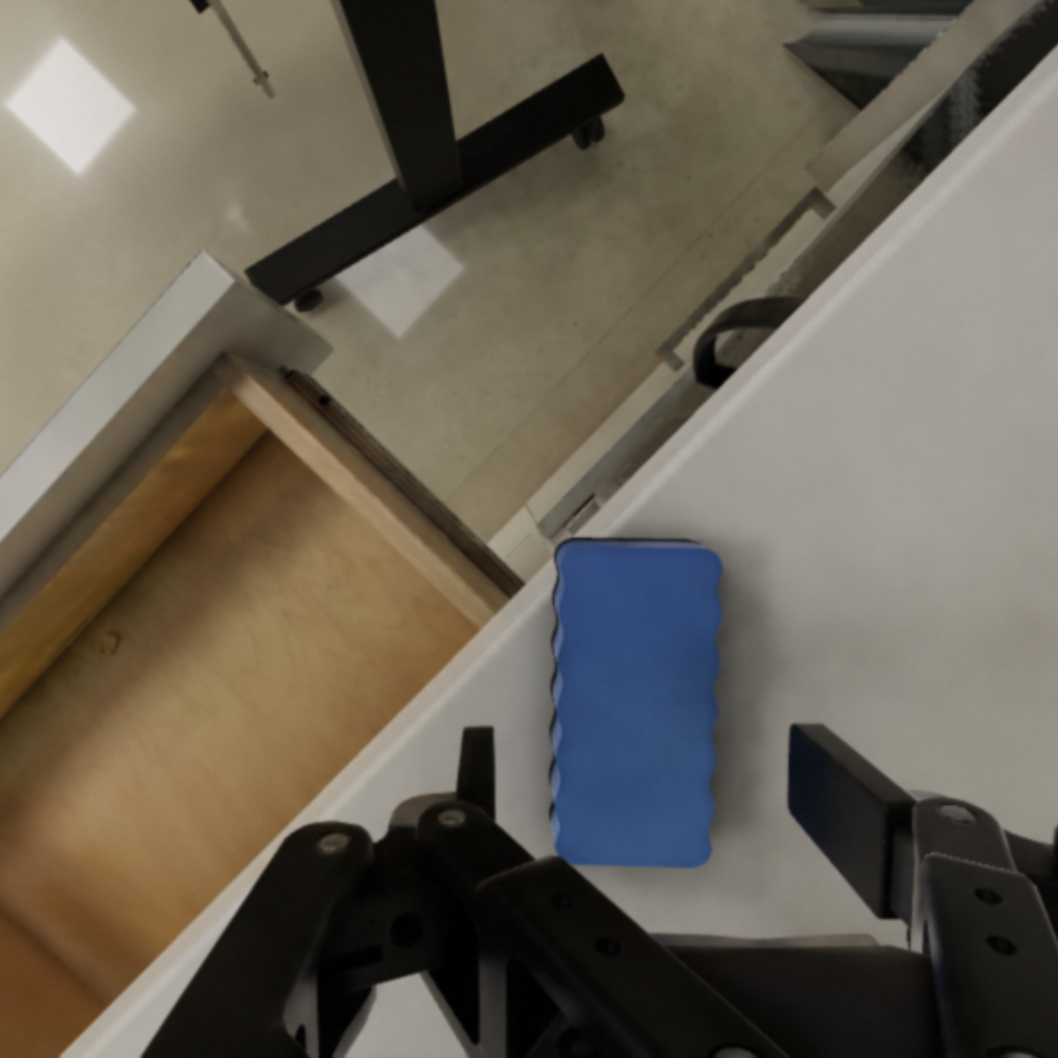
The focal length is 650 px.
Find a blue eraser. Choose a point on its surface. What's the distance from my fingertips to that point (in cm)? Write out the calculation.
Where the fingertips would meet: at (634, 752), depth ≈ 15.9 cm
Blue eraser: at (667, 719), depth ≈ 21.0 cm
Forward = object depth - fingertip depth = 21.0 - 15.9 = 5.1 cm
Right of the fingertips ≈ 2.2 cm
Down from the fingertips ≈ 0.8 cm
Straight-line distance = √(forward² + right² + down²) = √(5.1² + 2.2² + 0.8²) = 5.6 cm
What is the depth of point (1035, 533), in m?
0.22
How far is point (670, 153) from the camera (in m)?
1.04
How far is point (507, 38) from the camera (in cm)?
103.1
